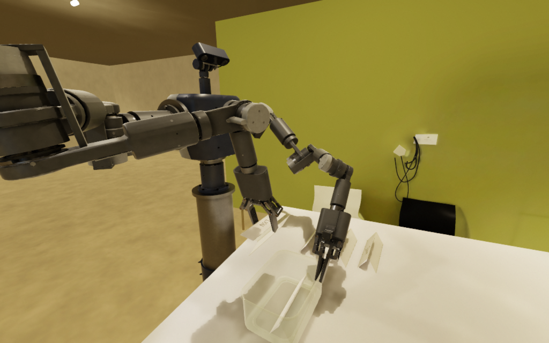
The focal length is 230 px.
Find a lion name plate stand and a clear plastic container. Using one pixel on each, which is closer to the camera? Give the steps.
Lion name plate stand: at (260, 231), depth ≈ 63.7 cm
Clear plastic container: at (268, 291), depth ≈ 71.1 cm
Compare the depths: 63.7 < 71.1
Closer to the camera: lion name plate stand
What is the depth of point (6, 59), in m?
0.251
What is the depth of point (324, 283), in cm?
74.4
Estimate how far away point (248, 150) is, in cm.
53.0
